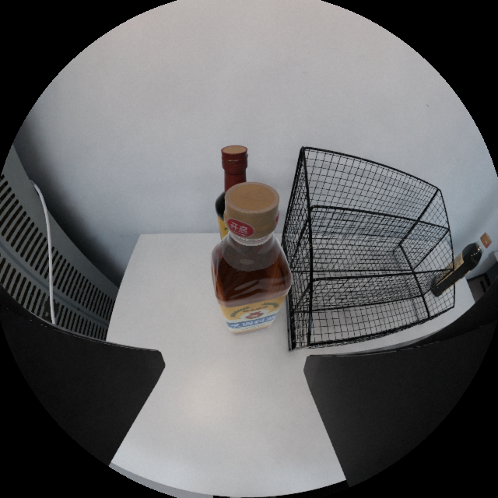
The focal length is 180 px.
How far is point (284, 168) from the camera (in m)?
0.299
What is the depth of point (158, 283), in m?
0.346
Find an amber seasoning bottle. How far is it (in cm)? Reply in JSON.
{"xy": [260, 267], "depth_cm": 12.7}
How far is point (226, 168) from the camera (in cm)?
19.5
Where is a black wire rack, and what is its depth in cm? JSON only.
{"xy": [289, 326], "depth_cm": 29.6}
